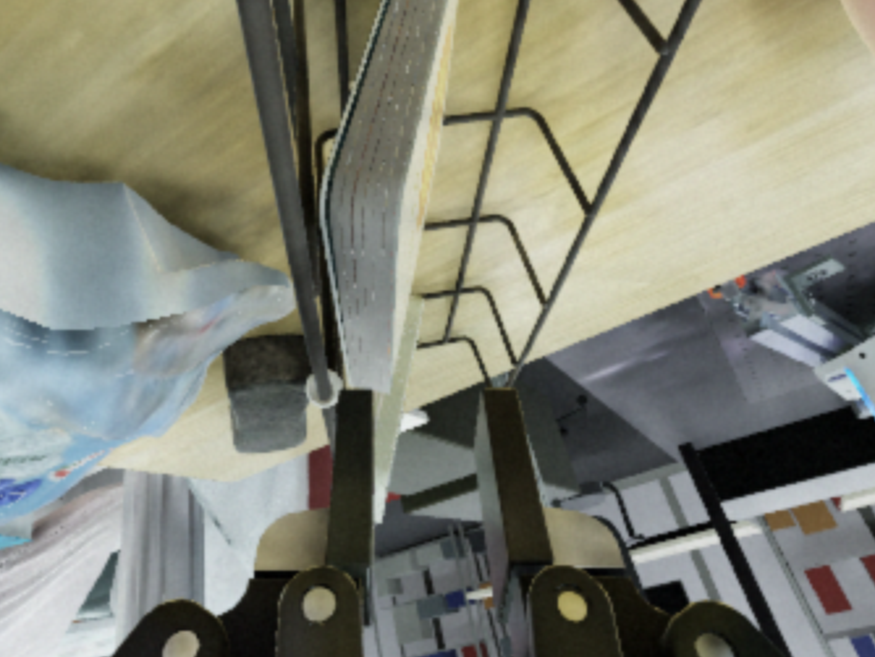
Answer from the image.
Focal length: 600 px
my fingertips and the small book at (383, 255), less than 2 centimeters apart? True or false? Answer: false
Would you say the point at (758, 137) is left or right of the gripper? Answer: right
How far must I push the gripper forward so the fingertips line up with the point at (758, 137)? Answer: 17.4 centimeters
